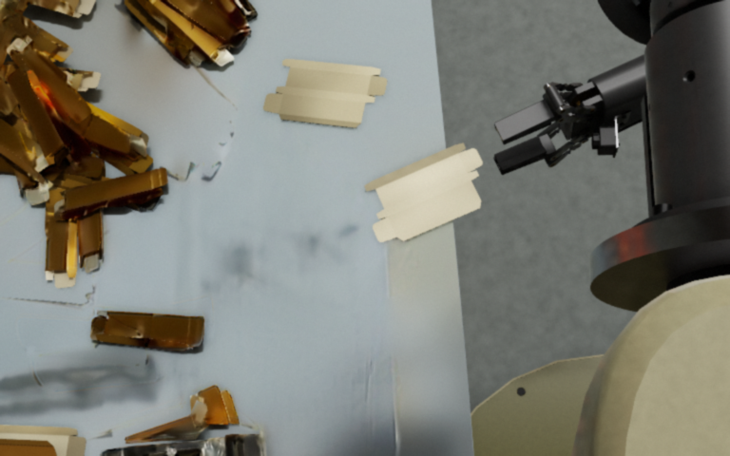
Q: Which would the camera see as farther away: pixel [493, 445] or the beige cardboard blank at [418, 192]?
A: pixel [493, 445]
B: the beige cardboard blank at [418, 192]
A: A
Q: Compared with the bent orange-brown carton at [218, 402], is pixel [476, 272] closer to the camera?
A: No
B: Yes
A: A
Q: Tell me the distance from the viewpoint to pixel [135, 144].
A: 97.3 centimetres
B: 182.9 centimetres
C: 27.6 centimetres
D: 51.8 centimetres
A: A
Q: More than 200 centimetres between the camera and pixel [409, 445]?
A: Yes
B: No
A: B
Q: Measured from the camera, is pixel [429, 159] farther than pixel [627, 360]?
A: Yes
B: No
A: A
Q: camera to pixel [444, 68] distance pls
A: 179.4 centimetres
B: 271.5 centimetres
A: A
